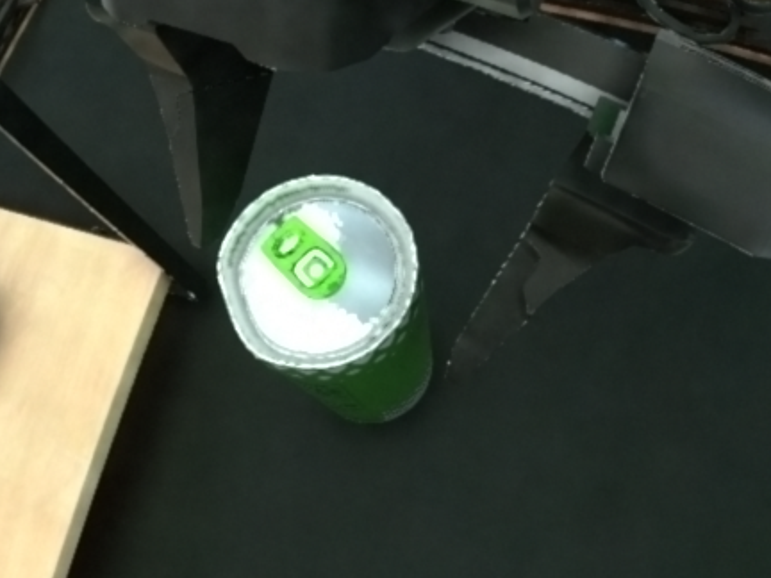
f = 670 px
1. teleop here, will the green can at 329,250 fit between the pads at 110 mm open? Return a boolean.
true
